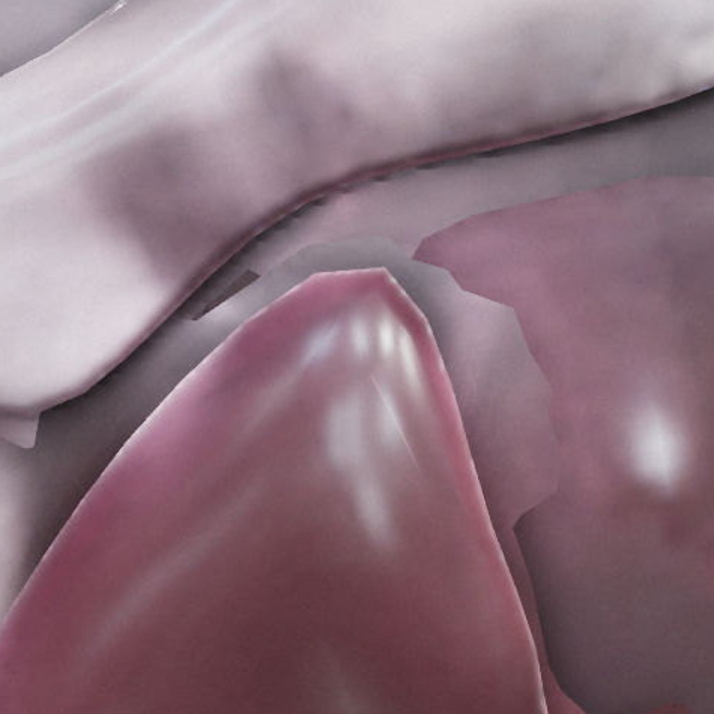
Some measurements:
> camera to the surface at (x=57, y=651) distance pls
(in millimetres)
80 millimetres or so.
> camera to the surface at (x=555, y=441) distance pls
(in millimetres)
89 millimetres or so.
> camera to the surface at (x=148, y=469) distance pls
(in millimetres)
82 millimetres or so.
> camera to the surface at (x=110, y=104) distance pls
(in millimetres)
79 millimetres or so.
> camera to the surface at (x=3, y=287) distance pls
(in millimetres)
81 millimetres or so.
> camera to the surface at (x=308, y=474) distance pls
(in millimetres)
77 millimetres or so.
